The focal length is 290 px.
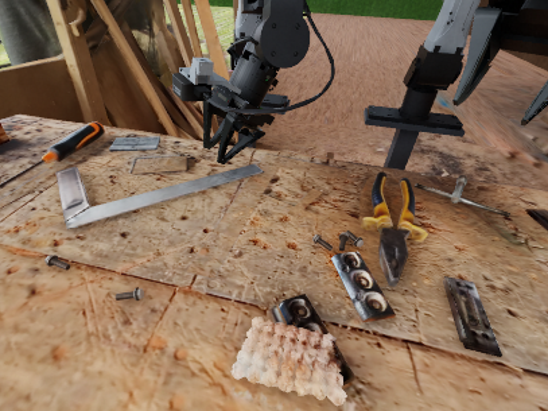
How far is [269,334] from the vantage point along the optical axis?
243 mm

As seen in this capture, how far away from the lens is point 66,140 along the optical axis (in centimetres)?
48.9

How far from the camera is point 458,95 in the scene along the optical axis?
0.991ft

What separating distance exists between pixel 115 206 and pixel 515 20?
1.611 feet

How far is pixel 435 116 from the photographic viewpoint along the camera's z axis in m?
0.689

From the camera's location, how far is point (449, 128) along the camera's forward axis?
658mm

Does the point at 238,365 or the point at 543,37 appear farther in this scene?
the point at 543,37

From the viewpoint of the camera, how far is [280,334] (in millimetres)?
242

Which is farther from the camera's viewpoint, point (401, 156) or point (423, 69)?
point (401, 156)

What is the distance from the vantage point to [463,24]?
536 millimetres

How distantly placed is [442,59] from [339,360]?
0.584 m

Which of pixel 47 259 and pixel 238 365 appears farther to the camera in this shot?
pixel 47 259

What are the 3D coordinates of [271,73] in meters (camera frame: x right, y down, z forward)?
(-0.004, -0.183, 0.406)

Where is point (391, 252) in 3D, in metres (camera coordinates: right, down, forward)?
(0.136, 0.055, 0.344)

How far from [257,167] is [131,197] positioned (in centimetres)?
21.0

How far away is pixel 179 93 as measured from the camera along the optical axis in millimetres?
372

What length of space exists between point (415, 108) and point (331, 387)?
24.35 inches
